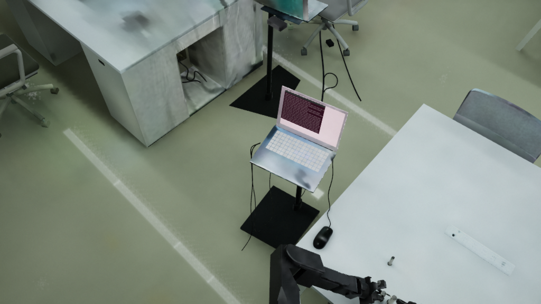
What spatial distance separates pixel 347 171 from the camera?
121.27 inches

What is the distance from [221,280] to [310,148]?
3.538 ft

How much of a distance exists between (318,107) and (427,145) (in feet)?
2.350

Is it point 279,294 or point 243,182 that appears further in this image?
point 243,182

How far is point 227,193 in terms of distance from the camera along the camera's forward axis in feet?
9.742

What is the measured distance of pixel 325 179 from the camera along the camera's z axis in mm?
3043

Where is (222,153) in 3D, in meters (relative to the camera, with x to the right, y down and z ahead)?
(-0.345, 0.013, 3.169)

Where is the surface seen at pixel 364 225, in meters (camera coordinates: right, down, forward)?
(0.423, 0.332, 2.003)

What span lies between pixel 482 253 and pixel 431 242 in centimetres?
21.4

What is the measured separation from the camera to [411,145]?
2278mm

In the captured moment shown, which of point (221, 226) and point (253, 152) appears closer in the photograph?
point (221, 226)

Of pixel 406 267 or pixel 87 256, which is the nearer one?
pixel 406 267

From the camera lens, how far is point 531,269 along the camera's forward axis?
1.881 metres

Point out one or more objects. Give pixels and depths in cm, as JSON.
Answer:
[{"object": "black corded computer mouse", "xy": [325, 234], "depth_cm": 193.5}, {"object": "laptop", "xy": [309, 113], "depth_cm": 195.8}]

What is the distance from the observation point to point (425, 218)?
6.649 feet

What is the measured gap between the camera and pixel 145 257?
2697 millimetres

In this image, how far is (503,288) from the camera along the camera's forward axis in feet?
6.013

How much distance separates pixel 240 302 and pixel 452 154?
1.412m
